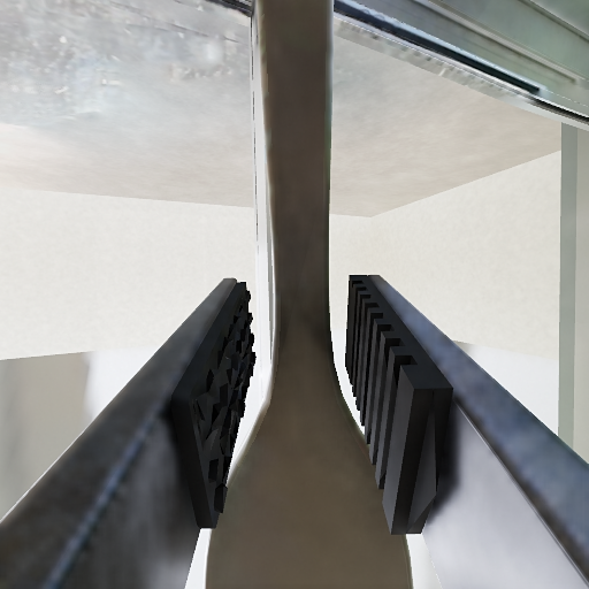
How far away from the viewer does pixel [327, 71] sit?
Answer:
From the viewpoint of this photo, pixel [327, 71] is 0.066 m away.
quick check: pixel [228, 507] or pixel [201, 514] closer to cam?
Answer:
Between pixel [201, 514] and pixel [228, 507], the nearer to the camera turns out to be pixel [201, 514].
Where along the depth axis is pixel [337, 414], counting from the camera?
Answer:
The depth of pixel [337, 414] is 0.068 m.
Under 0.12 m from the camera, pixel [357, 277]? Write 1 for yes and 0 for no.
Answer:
1
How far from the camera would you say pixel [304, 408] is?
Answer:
The z-distance from the camera to pixel [304, 408] is 0.069 m.
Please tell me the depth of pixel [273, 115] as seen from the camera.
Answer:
Pixel [273, 115] appears at a camera distance of 0.066 m.
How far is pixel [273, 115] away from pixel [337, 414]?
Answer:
A straight line from pixel [273, 115] to pixel [337, 414] would be 0.072 m long.
